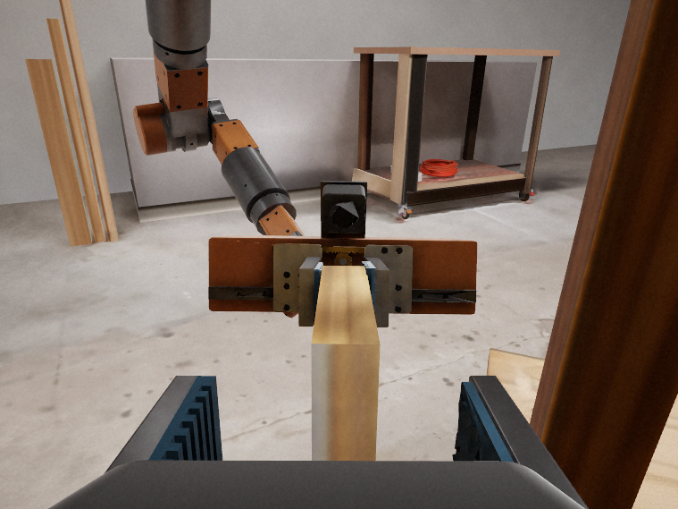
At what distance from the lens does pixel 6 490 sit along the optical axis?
0.945m

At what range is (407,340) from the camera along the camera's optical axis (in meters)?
1.455

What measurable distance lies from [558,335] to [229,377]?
1.178 meters

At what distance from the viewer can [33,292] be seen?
67.44 inches

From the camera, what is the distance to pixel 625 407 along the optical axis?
0.648ft

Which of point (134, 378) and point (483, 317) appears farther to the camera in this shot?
point (483, 317)

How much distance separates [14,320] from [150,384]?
65.5cm

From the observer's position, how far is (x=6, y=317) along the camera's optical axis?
1.551m

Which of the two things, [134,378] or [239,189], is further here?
[134,378]

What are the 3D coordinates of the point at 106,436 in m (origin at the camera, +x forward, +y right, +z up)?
(1.080, -0.553, -0.432)

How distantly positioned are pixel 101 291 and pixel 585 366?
183.5 centimetres

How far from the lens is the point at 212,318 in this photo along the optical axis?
1.555 meters

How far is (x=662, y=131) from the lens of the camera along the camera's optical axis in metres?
0.156

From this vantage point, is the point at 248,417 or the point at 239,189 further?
the point at 248,417

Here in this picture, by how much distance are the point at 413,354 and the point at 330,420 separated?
1.308 m

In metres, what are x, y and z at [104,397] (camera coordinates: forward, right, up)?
(1.196, -0.620, -0.377)

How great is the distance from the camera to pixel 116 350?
1.387 metres
